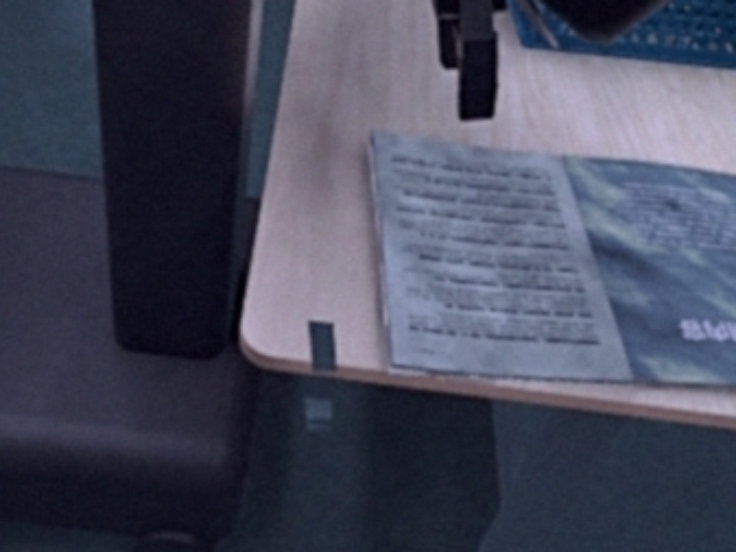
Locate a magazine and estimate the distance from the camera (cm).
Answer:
(553, 308), 71.9 cm

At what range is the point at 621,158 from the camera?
34.56 inches

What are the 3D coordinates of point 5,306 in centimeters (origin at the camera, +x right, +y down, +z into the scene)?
(-44.9, 3.8, 108.5)

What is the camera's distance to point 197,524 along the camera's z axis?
1.066 m

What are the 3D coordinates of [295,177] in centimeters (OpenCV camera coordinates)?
(-6.4, -8.7, 78.5)

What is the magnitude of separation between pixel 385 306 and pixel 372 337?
0.104 feet

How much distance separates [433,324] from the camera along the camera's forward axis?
2.242 ft

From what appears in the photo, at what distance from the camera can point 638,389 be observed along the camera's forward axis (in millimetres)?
687

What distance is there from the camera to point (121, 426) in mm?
1004

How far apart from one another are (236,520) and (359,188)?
51.3 cm

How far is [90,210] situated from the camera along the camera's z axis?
1214 mm

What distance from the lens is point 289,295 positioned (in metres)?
0.693

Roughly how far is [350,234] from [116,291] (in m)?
0.370

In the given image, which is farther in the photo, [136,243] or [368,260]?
[136,243]

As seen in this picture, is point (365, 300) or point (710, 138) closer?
point (365, 300)

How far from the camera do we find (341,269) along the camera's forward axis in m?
0.720

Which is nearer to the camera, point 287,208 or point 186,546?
point 287,208

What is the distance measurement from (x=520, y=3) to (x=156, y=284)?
70.4 centimetres
